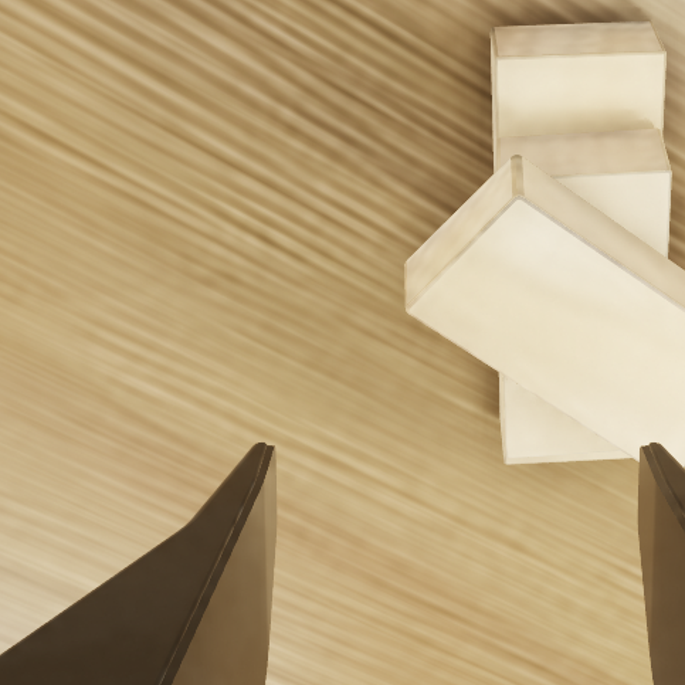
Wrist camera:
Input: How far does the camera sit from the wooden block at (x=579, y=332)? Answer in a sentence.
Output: Its depth is about 24.4 cm.
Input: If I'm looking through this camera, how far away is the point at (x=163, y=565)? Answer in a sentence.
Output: It's about 16.0 cm away.
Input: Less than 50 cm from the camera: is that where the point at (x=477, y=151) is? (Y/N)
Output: Y
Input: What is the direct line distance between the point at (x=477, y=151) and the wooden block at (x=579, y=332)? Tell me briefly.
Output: About 4.8 cm, straight-line.
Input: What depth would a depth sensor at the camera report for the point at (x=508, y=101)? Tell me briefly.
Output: Close to 25.2 cm.
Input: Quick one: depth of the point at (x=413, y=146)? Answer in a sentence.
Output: It's roughly 27.4 cm from the lens.
